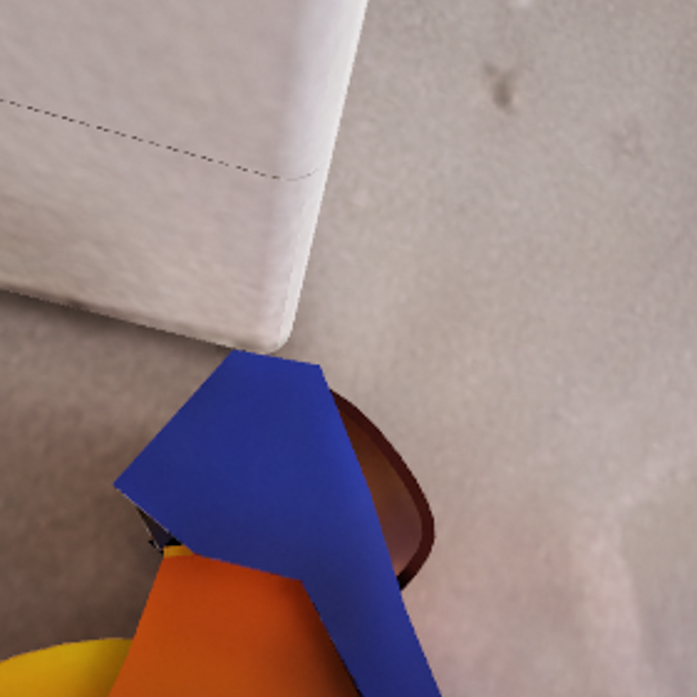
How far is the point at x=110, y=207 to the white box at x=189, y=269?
My estimate is 22mm.

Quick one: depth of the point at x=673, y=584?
Estimated at 208mm.

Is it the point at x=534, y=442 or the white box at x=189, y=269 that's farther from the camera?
The point at x=534, y=442 sits farther back.

